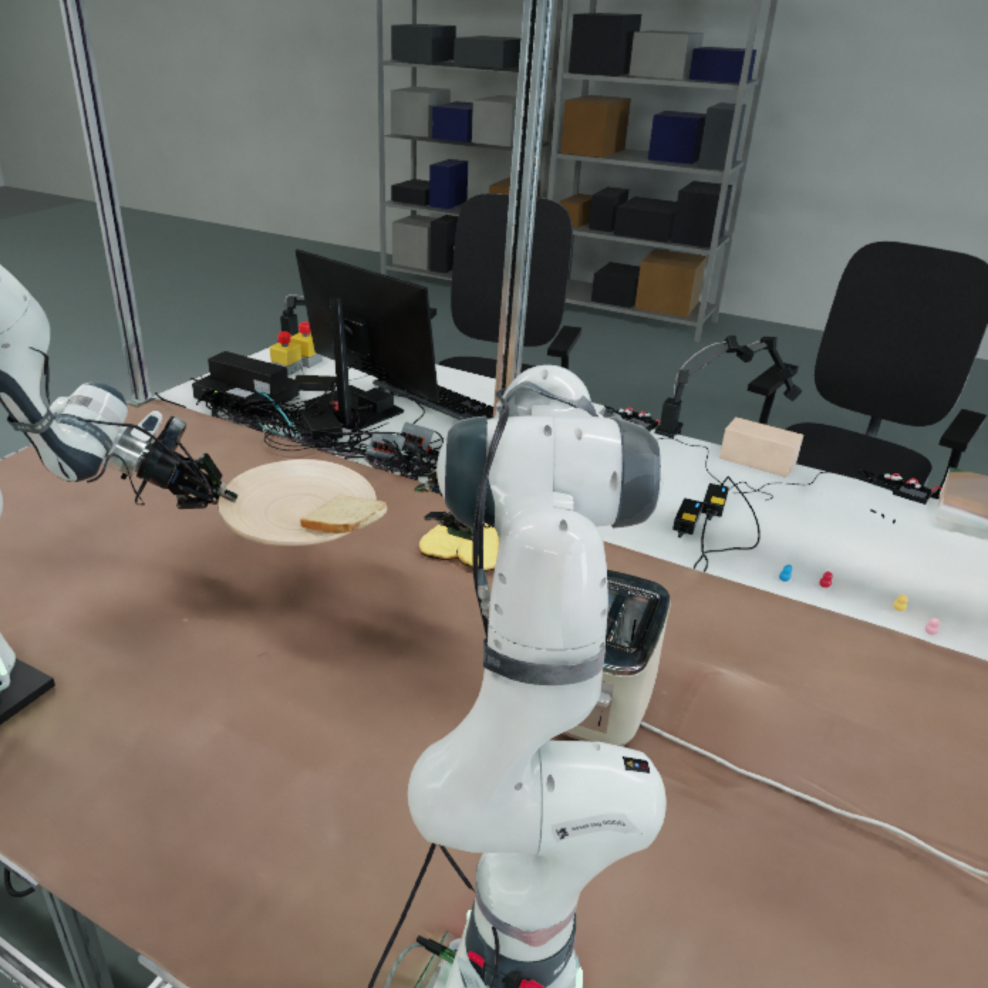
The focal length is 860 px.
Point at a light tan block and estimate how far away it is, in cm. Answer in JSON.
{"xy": [778, 457], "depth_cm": 218.9}
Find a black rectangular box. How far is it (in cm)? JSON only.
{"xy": [223, 371], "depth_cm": 249.9}
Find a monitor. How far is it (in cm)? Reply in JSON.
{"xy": [370, 304], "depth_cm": 228.0}
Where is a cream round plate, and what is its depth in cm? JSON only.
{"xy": [304, 482], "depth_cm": 176.4}
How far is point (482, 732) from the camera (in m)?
0.816
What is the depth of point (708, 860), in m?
1.222
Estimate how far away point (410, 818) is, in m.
1.275
